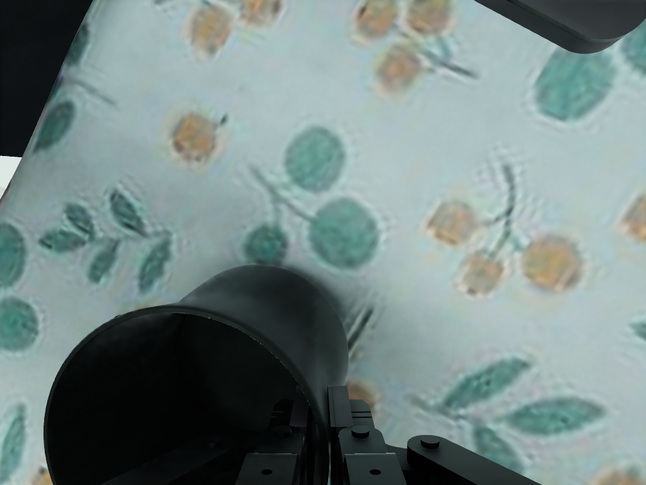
depth gap pixel (120, 343) vs pixel (294, 451)	4.9 cm
point-to-point distance pixel (334, 150)–pixel (179, 151)	7.9 cm
pixel (120, 343) → pixel (294, 451) length	8.2 cm
